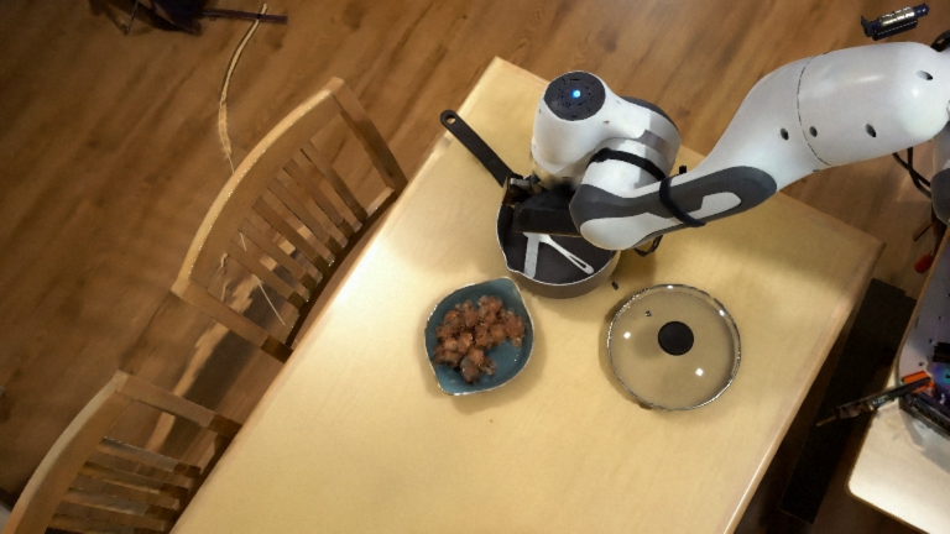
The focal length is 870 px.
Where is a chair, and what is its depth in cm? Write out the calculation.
Position in the image: (316, 111)
Edges: (221, 323), (366, 111)
Size in pixels = √((366 − 221)² + (323 − 111)²) = 257 px
Physical size ≈ 46.8 cm
Distance from the camera = focal length × physical size / size in pixels = 870 × 46.8 / 257 = 158.4 cm
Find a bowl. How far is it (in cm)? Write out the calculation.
Position in the image: (512, 362)
Edges: (425, 355), (531, 320)
Size in pixels = √((531 − 425)² + (355 − 320)²) = 112 px
Physical size ≈ 18.2 cm
Distance from the camera = focal length × physical size / size in pixels = 870 × 18.2 / 112 = 141.4 cm
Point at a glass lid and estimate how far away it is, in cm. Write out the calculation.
Position in the image: (693, 352)
Edges: (607, 347), (740, 347)
Size in pixels = 740 − 607 = 133 px
Physical size ≈ 20.6 cm
Distance from the camera = focal length × physical size / size in pixels = 870 × 20.6 / 133 = 134.8 cm
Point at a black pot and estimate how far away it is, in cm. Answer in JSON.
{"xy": [548, 272], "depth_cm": 147.1}
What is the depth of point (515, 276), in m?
1.44
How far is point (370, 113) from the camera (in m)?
2.51
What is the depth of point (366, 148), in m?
1.71
